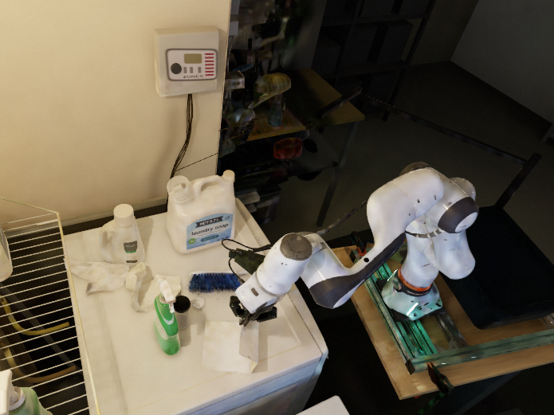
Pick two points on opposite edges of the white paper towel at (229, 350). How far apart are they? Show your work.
Real size ≈ 14.6 cm
Edges: (229, 371), (230, 321)
Apparent size = √((230 - 229)² + (371 - 321)²) = 50 px
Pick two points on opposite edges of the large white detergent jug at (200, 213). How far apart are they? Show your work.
Real size ≈ 24.5 cm
Edges: (167, 221), (234, 206)
Apparent size = √((234 - 167)² + (221 - 206)²) = 69 px
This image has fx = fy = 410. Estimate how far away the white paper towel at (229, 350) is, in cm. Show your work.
Depth = focal length · real size / apparent size = 410 · 14.6 / 50 = 119.7 cm
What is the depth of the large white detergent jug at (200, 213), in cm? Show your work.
Depth = focal length · real size / apparent size = 410 · 24.5 / 69 = 145.6 cm
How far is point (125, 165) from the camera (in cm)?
147.2
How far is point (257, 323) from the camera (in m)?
1.16
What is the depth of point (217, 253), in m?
1.43
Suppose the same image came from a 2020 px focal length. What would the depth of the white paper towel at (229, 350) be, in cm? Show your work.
Depth = focal length · real size / apparent size = 2020 · 14.6 / 50 = 589.8 cm
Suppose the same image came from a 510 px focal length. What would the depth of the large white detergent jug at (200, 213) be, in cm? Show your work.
Depth = focal length · real size / apparent size = 510 · 24.5 / 69 = 181.1 cm
